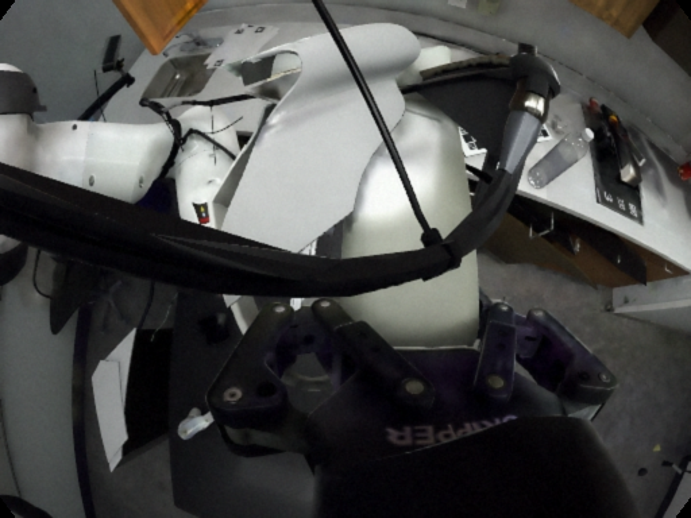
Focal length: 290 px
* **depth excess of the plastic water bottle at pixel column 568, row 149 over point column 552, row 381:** 0.441 metres.
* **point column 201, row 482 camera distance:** 0.650 metres.
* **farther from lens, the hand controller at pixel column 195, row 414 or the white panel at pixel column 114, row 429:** The white panel.
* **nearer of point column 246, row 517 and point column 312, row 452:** Point column 312, row 452.
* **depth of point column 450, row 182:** 0.132 metres.
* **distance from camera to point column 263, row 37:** 0.925 metres.
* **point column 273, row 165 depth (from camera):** 0.125 metres.
